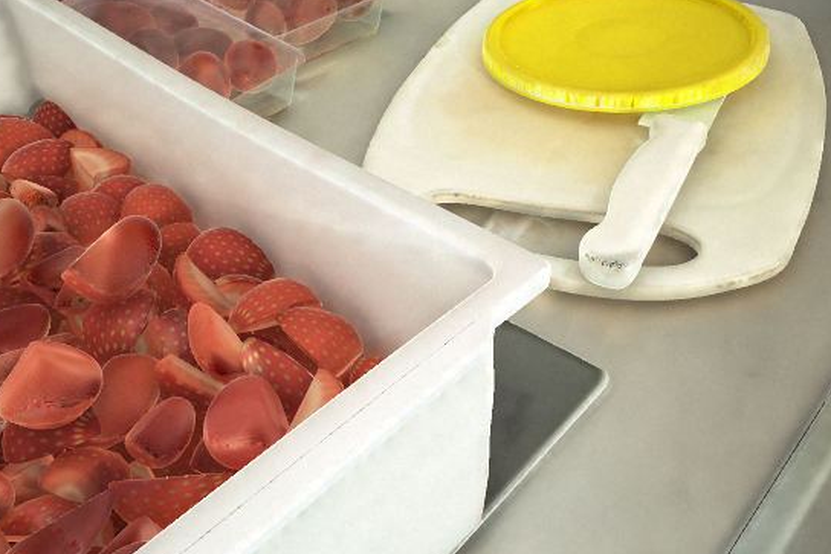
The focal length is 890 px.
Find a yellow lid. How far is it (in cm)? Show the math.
Pixel: (558, 43)
Endpoints: (482, 46), (769, 46)
Size in pixels = 769 - 482 = 287 px
Actual size ~ 16.0 cm
Distance from the camera = focal length * actual size / size in pixels = 890 * 16.0 / 287 = 49.6 cm
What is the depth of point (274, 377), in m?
0.267
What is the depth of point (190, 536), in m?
0.163
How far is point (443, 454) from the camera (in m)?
0.239
